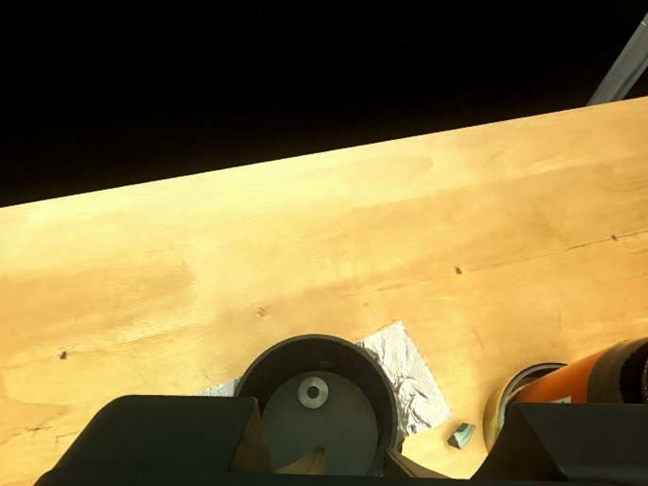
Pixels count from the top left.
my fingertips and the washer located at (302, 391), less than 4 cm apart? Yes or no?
No
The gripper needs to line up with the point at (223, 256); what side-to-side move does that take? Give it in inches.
Left by 3.9 in
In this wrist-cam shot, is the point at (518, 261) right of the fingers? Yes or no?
Yes
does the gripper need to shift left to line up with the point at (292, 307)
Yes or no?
Yes
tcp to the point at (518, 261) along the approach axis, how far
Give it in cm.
17.1 cm
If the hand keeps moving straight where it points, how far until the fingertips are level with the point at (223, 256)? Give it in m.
0.167 m
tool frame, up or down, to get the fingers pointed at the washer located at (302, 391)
Down
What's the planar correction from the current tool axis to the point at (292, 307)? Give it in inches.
Left by 1.6 in, down by 0.4 in
